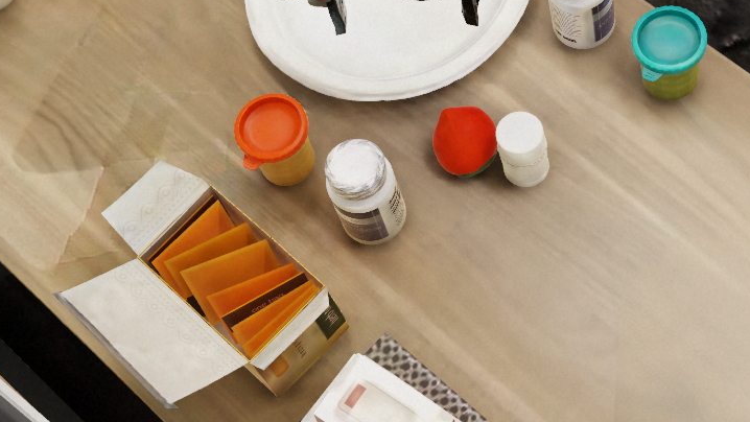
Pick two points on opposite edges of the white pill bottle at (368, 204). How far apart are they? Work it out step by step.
Actual size ~ 4.5 cm
Edges: (338, 215), (400, 194)
Apparent size = sqrt((400 - 338)**2 + (215 - 194)**2) = 65 px
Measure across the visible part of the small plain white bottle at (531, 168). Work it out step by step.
Actual size ~ 3.1 cm
Edges: (504, 172), (549, 166)
Apparent size = sqrt((549 - 504)**2 + (172 - 166)**2) = 45 px
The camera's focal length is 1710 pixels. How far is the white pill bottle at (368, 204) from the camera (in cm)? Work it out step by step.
Distance from the camera = focal length * actual size / apparent size = 1710 * 4.5 / 65 = 118.4 cm
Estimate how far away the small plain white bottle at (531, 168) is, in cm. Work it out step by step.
Distance from the camera = focal length * actual size / apparent size = 1710 * 3.1 / 45 = 117.8 cm
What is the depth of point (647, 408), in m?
1.105
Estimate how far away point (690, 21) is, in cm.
117.2
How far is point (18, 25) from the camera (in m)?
1.309
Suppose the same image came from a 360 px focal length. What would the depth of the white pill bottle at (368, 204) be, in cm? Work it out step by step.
Distance from the camera = focal length * actual size / apparent size = 360 * 4.5 / 65 = 24.9 cm
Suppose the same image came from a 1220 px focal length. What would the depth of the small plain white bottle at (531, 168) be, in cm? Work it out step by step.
Distance from the camera = focal length * actual size / apparent size = 1220 * 3.1 / 45 = 84.0 cm
